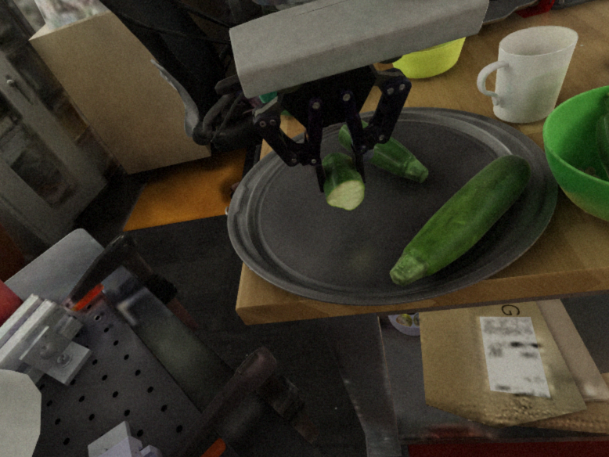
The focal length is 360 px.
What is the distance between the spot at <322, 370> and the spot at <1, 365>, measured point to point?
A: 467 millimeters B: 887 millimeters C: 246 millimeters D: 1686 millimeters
B: 887 millimeters
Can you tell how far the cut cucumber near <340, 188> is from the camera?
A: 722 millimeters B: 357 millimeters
B: 357 millimeters
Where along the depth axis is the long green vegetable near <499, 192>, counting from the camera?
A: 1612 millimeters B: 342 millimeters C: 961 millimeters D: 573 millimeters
B: 342 millimeters
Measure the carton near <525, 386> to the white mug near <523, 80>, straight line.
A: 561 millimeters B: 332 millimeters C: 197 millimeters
A: 561 millimeters
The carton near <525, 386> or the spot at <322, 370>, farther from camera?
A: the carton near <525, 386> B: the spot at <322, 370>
B: the spot at <322, 370>
